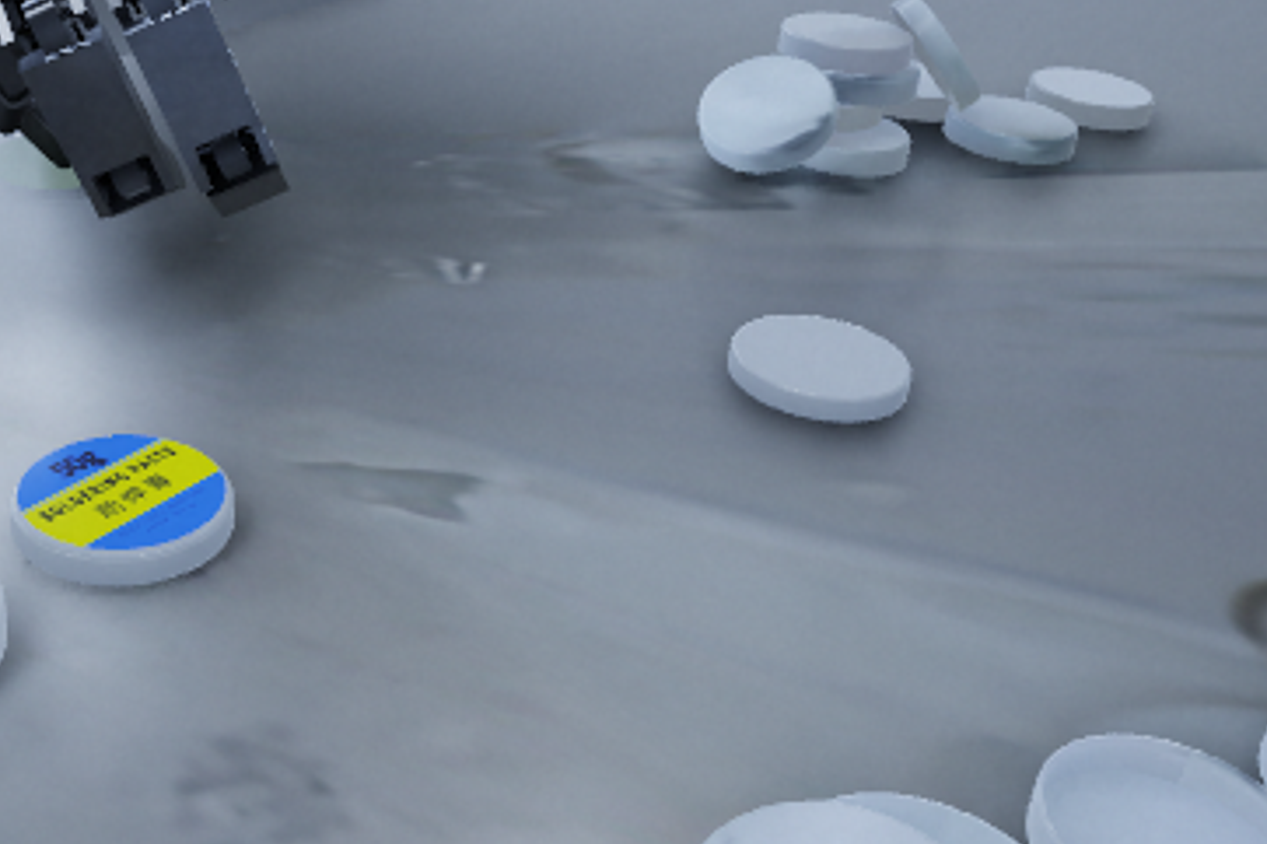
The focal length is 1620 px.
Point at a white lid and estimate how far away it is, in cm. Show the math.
Pixel: (869, 386)
Edges: (728, 350), (909, 386)
Size in pixels = √((909 − 728)² + (386 − 350)²) = 185 px
True size ≈ 5.2 cm
Depth = focal length × true size / size in pixels = 1620 × 5.2 / 185 = 45.5 cm
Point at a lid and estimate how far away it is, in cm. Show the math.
Pixel: (1093, 92)
Edges: (1029, 83), (1150, 114)
Size in pixels = √((1150 − 1029)² + (114 − 83)²) = 125 px
True size ≈ 5.1 cm
Depth = focal length × true size / size in pixels = 1620 × 5.1 / 125 = 66.1 cm
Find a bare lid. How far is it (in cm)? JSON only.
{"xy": [1181, 817], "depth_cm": 32.1}
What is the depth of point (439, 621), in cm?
35.9
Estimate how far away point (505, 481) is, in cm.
41.1
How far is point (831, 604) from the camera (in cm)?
37.6
